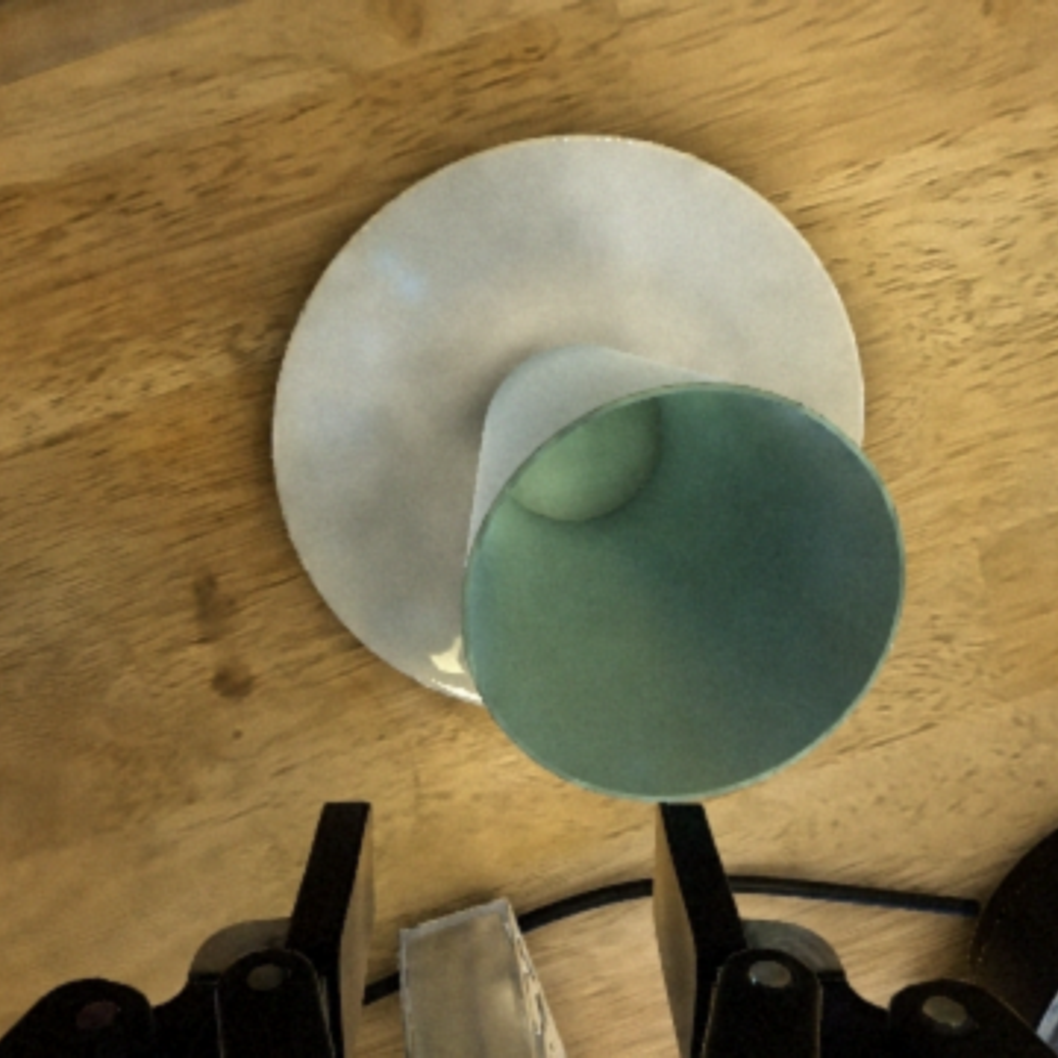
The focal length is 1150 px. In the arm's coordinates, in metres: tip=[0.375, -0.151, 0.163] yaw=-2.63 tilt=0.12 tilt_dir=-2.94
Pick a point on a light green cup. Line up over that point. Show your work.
Light green cup: pixel (650, 615)
Where the gripper would land: (443, 502)
Offset right in the picture ≈ 0.050 m
Offset up in the picture ≈ -0.013 m
Picture right, in the arm's axes = (cos(yaw), sin(yaw)) = (cos(-2.63), sin(-2.63)) = (-0.872, -0.490)
Picture up, in the arm's axes = (-sin(yaw), cos(yaw)) = (0.490, -0.872)
Move = offset right * picture right + offset up * picture up = 0.050 * (-0.872, -0.490) + (-0.013) * (0.490, -0.872) = (-0.050, -0.013) m
Target = tip + move = (0.375, -0.151) + (-0.050, -0.013) = (0.325, -0.164) m
Length of the move = sqrt((-0.050)^2 + (-0.013)^2) = 0.052 m
Lined up before the move (within 0.02 m)? 0.052 >= 0.02, so no
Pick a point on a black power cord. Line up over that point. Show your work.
Black power cord: pixel (894, 900)
Where the gripper would land: (443, 502)
Offset right in the picture ≈ 0.157 m
Offset up in the picture ≈ -0.151 m
Picture right, in the arm's axes = (cos(yaw), sin(yaw)) = (cos(-2.63), sin(-2.63)) = (-0.872, -0.490)
Picture up, in the arm's axes = (-sin(yaw), cos(yaw)) = (0.490, -0.872)
Move = offset right * picture right + offset up * picture up = 0.157 * (-0.872, -0.490) + (-0.151) * (0.490, -0.872) = (-0.211, 0.055) m
Target = tip + move = (0.375, -0.151) + (-0.211, 0.055) = (0.164, -0.096) m
Length of the move = sqrt((-0.211)^2 + 0.055^2) = 0.218 m
Lined up before the move (within 0.02 m)? 0.218 >= 0.02, so no
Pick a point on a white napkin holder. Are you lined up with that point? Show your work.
White napkin holder: pixel (504, 909)
Where the gripper would land: (443, 502)
Offset right in the picture ≈ 0.018 m
Offset up in the picture ≈ -0.143 m
Picture right, in the arm's axes = (cos(yaw), sin(yaw)) = (cos(-2.63), sin(-2.63)) = (-0.872, -0.490)
Picture up, in the arm's axes = (-sin(yaw), cos(yaw)) = (0.490, -0.872)
Move = offset right * picture right + offset up * picture up = 0.018 * (-0.872, -0.490) + (-0.143) * (0.490, -0.872) = (-0.086, 0.116) m
Target = tip + move = (0.375, -0.151) + (-0.086, 0.116) = (0.289, -0.035) m
Length of the move = sqrt((-0.086)^2 + 0.116^2) = 0.144 m
Lined up (within 0.02 m)? 0.144 >= 0.02, so no
